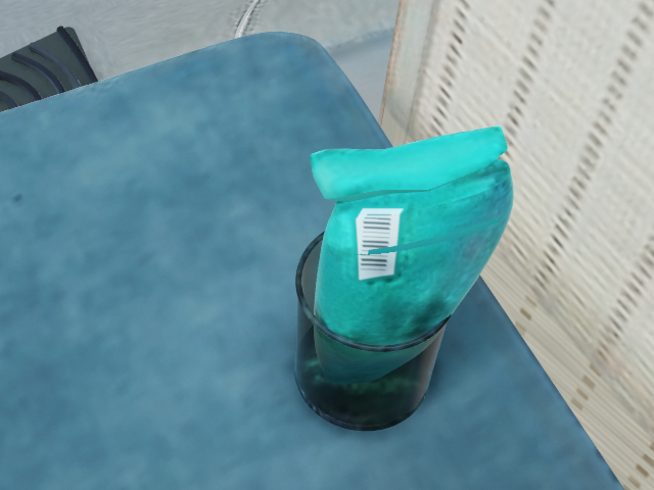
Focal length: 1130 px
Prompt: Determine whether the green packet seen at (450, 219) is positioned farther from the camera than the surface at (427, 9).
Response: nope

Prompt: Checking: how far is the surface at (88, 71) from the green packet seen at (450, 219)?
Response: about 55.6in

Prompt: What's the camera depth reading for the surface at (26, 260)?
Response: about 28.3in

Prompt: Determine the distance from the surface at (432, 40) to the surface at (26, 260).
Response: about 12.6in

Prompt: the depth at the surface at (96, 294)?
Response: about 27.8in

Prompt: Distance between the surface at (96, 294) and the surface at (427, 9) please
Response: about 11.8in

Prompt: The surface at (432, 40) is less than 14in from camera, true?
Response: nope

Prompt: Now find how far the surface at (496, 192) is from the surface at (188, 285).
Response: about 9.5in

